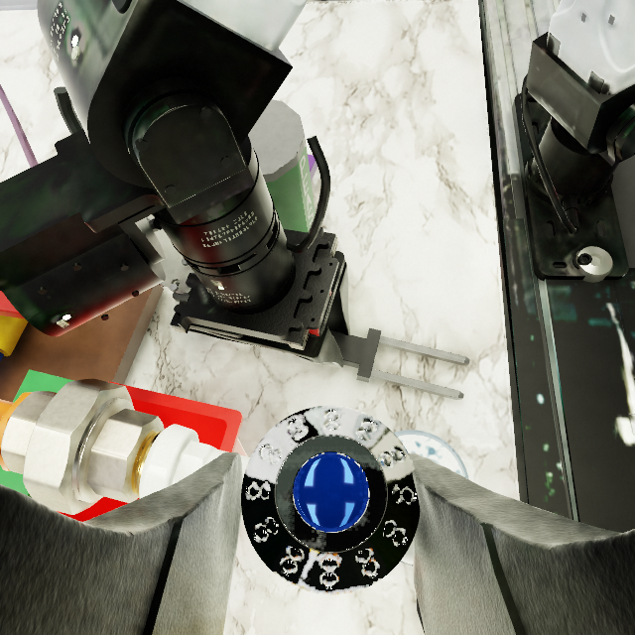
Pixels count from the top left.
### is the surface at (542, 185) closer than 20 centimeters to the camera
no

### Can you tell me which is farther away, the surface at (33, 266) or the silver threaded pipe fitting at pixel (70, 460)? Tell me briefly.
Looks like the surface at (33, 266).

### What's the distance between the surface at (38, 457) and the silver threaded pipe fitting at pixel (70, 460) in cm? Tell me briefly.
Somewhere around 1 centimeter.

